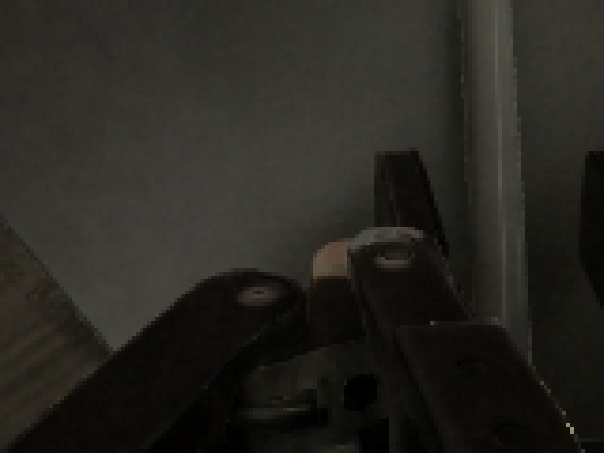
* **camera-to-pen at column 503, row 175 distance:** 17.8 cm.
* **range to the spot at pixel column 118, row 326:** 17.8 cm.
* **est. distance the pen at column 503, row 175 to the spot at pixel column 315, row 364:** 7.4 cm.
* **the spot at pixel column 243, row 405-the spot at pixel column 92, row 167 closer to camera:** The spot at pixel column 243, row 405.
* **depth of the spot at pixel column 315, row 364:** 11.9 cm.
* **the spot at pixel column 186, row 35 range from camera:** 18.7 cm.
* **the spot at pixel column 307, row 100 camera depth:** 18.8 cm.
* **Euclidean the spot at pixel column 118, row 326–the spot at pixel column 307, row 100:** 5.5 cm.
